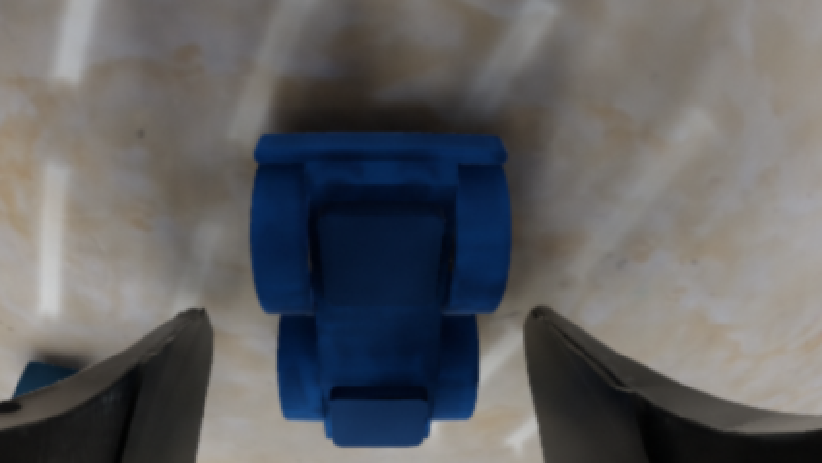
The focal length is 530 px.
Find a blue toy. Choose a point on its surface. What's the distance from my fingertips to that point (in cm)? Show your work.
Where the fingertips would meet: at (370, 301), depth: about 14.2 cm
Blue toy: at (398, 330), depth: about 13.3 cm
Forward = object depth - fingertip depth = 13.3 - 14.2 = -0.9 cm
Right of the fingertips: about 0.7 cm
Down from the fingertips: about 0.7 cm
Distance = sqrt(forward^2 + right^2 + down^2) = sqrt((-0.9)^2 + 0.7^2 + 0.7^2) = 1.3 cm
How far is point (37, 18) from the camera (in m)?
0.100
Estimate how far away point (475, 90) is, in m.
0.117
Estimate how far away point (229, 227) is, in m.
0.142
